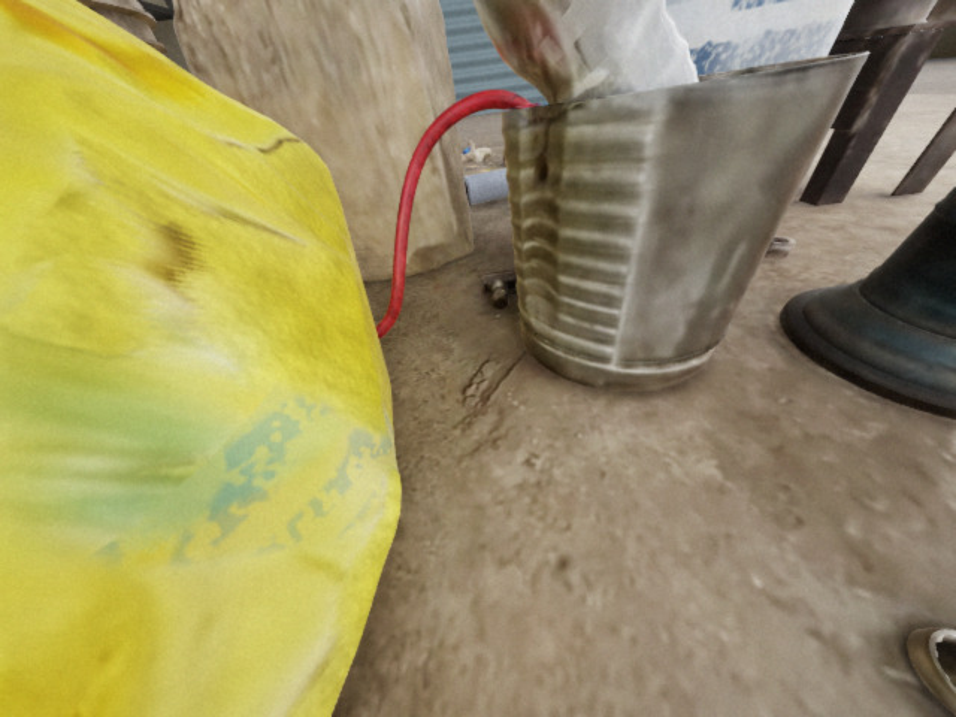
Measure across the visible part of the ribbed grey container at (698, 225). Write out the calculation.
Real size ≈ 15.6 cm
Opposite edges: (679, 85), (716, 346)
Size in the image = sqrt((716 - 679)^2 + (346 - 85)^2) = 264 px
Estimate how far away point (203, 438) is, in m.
0.083
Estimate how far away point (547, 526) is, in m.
0.162
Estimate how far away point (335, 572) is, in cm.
10.4
